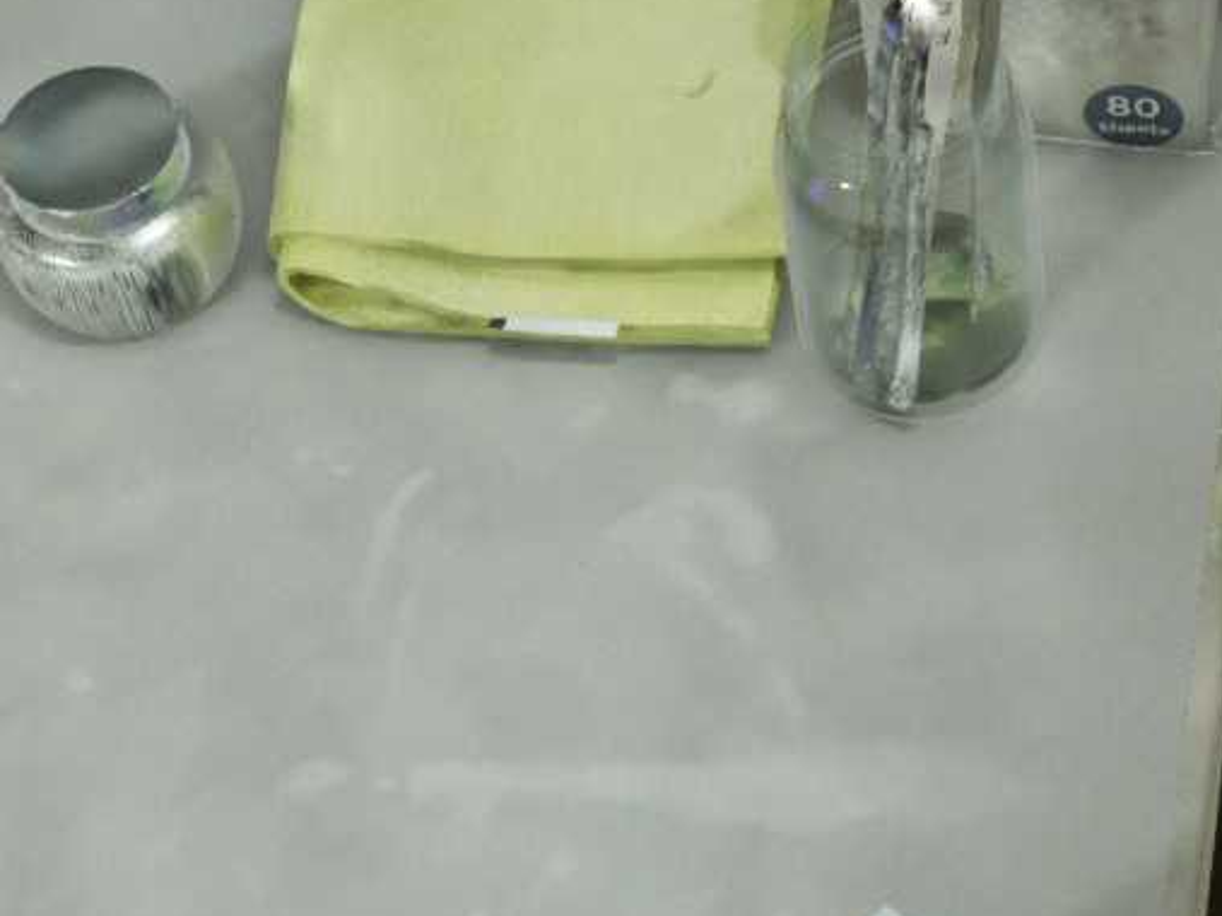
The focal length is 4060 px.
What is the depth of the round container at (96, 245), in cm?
134.2
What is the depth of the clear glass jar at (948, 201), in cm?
125.7
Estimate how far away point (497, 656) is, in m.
1.279
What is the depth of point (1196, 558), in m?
1.282
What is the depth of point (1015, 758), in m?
1.247
